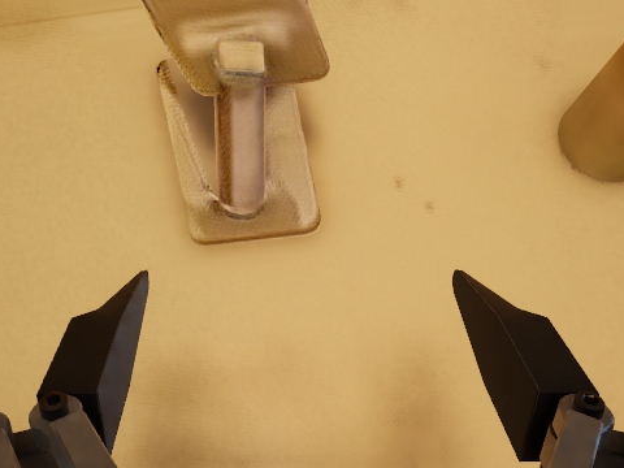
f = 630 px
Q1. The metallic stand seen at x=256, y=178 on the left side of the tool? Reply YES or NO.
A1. YES.

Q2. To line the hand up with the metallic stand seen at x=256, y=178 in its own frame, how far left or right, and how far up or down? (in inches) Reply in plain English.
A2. The in-plane displacement from the gripper axis to the metallic stand seen at x=256, y=178 amounts to 0.5 in left and 0.6 in down.

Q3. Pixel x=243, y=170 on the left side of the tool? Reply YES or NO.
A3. YES.

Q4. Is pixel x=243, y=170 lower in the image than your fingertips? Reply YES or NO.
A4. NO.

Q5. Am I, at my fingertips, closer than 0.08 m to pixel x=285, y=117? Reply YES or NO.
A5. NO.

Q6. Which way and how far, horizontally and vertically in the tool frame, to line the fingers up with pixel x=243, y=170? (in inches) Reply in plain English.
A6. To line the gripper up with pixel x=243, y=170 in its own frame, it should move 0.8 in left and 0.4 in down.

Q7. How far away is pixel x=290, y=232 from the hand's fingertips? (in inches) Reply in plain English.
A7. Straight-line range from the fingertips to pixel x=290, y=232: 4.6 in.

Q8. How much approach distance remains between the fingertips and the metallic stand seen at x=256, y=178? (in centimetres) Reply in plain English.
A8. Along the tool axis, the metallic stand seen at x=256, y=178 sits beyond the tool tip by 10.4 cm.

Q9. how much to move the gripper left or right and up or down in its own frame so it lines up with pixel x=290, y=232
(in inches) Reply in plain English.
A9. The alignment correction needed for pixel x=290, y=232 in the end effector's frame is 0.1 in right and 1.8 in down.

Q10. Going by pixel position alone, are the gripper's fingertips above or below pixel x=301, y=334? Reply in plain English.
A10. The gripper's fingertips appear above pixel x=301, y=334 in the photo.

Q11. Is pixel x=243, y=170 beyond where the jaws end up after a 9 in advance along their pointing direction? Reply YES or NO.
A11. NO.

